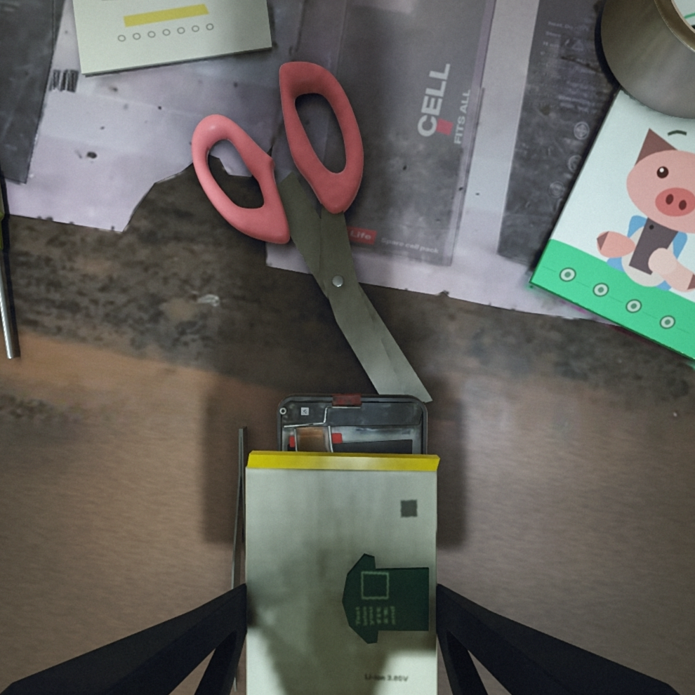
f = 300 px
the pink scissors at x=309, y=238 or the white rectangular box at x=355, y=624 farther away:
The pink scissors
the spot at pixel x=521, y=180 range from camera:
0.16 m
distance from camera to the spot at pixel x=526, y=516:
0.16 m
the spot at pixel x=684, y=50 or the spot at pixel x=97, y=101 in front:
The spot at pixel x=684, y=50
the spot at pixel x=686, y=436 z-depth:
0.16 m
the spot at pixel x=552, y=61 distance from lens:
0.16 m
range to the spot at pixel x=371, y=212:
0.16 m
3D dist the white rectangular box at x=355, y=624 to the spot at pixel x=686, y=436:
0.19 m
